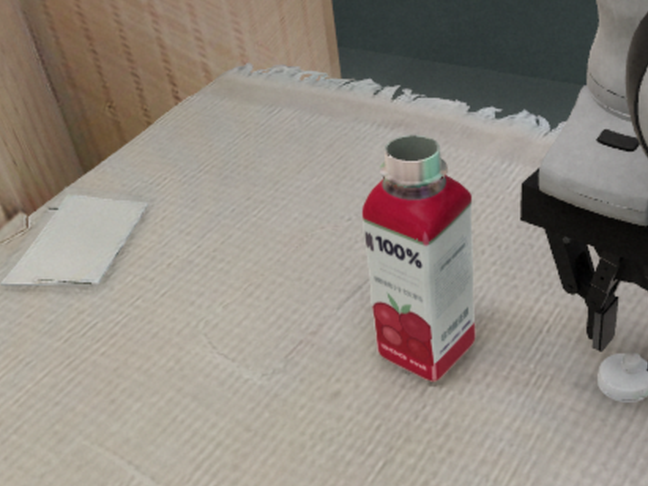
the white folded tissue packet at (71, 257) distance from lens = 81.0 cm
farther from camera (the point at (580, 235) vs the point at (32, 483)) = The point at (32, 483)
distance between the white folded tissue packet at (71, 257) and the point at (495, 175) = 40.9 cm
